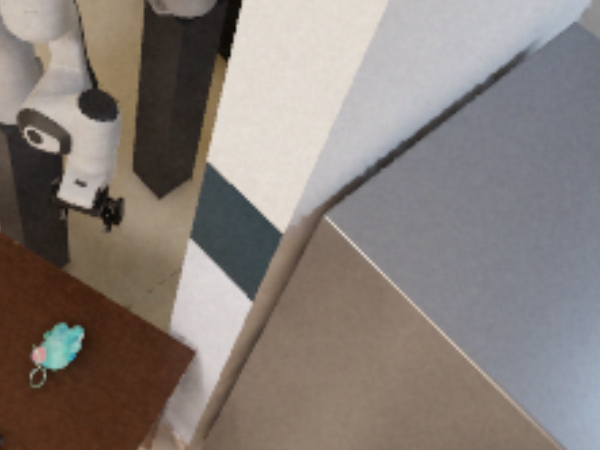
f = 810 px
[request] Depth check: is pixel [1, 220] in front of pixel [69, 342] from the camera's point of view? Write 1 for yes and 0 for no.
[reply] 0
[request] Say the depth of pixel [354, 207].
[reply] 1.08 m
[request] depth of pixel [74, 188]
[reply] 1.38 m
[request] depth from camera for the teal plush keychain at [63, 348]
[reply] 1.49 m
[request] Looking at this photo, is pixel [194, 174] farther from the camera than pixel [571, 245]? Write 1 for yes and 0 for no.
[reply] 1
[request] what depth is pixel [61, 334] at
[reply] 1.51 m
